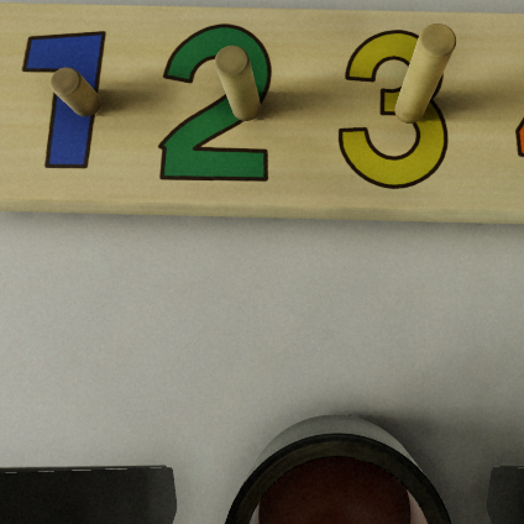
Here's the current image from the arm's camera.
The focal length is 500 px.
Horizontal and vertical move so the jaws point at the wooden peg toy (millimeters)? Positive means left and up.
Answer:
[-4, 72]
In the camera's picture, would you move the gripper up or down to point at pixel (101, 22)?
Answer:
up
In gripper-forward terms, how far away is the wooden peg toy from the tips (millimeters)?
Answer:
43
In the eye-in-hand camera, how far vertically is pixel (384, 314) from the gripper's approach line (millimeters)? Positive means up.
Answer:
25
how much further forward from fingertips to pixel (101, 22)
(Unit: millimeters)
Answer:
58
Does the direction the gripper faces take it within 21mm of pixel (197, 425)? True or false?
Answer:
false
Does pixel (384, 314) appear on the right-hand side relative to the gripper? True or false?
Answer:
true
Need the left-right offset of pixel (101, 22) wrt the fingertips. (Unit: millimeters) Positive means left.
Answer:
60
